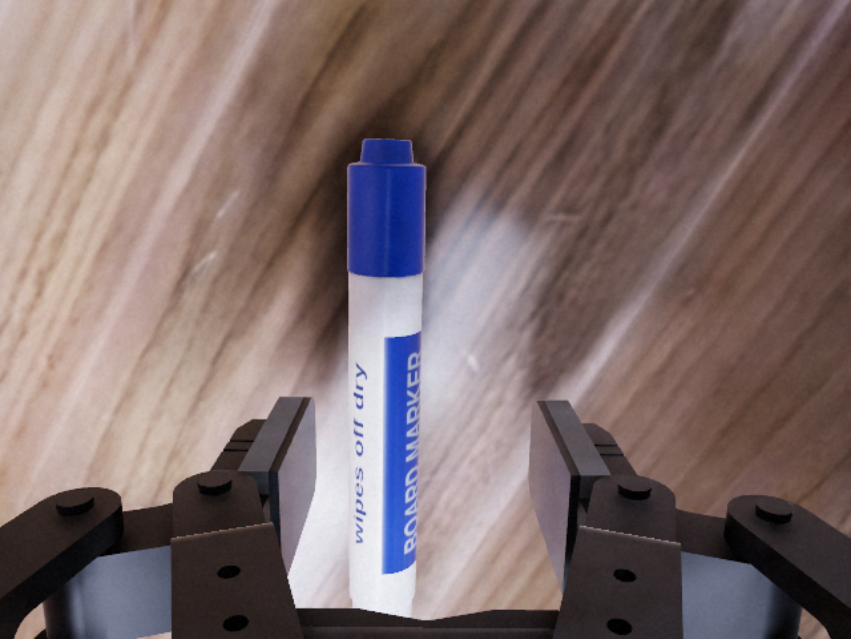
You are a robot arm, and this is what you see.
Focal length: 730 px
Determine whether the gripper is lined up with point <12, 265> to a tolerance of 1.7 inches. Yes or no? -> no
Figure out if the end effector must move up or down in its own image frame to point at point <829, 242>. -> up
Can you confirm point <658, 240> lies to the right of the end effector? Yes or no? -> yes
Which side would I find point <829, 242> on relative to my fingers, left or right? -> right
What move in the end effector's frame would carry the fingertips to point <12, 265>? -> left: 3.8 inches, up: 1.3 inches, forward: 1.2 inches
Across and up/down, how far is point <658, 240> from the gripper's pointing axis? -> right: 2.2 inches, up: 1.5 inches
